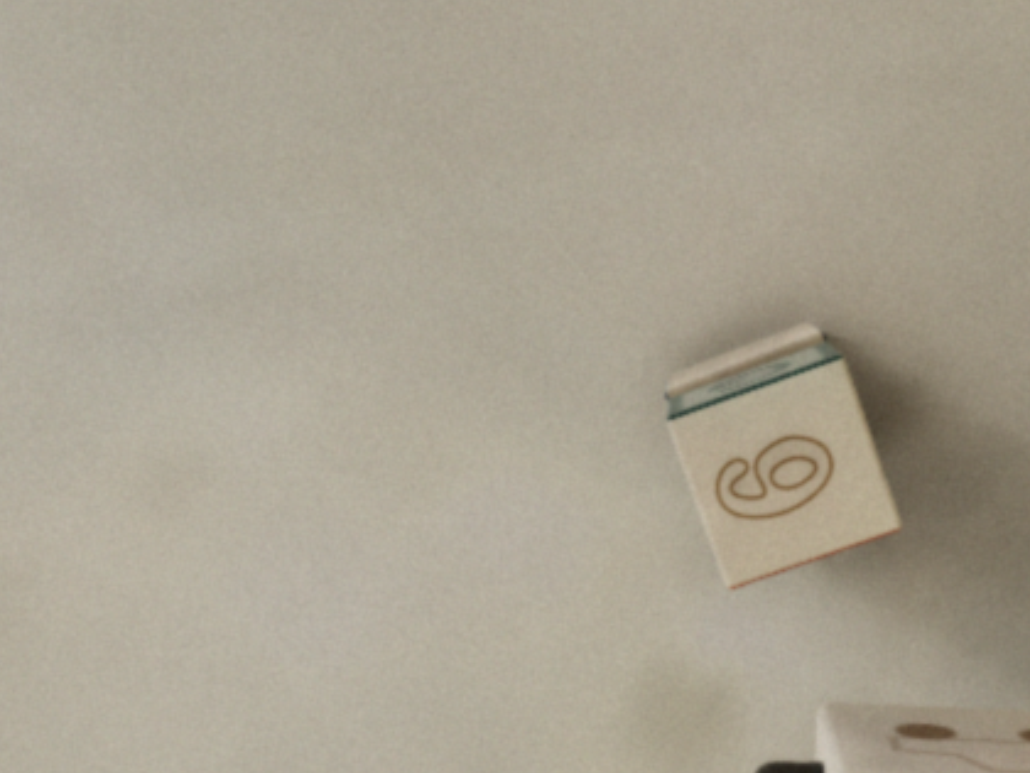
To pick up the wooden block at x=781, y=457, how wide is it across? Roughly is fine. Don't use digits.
One inch.
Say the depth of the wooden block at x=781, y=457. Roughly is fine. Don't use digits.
Eleven inches.
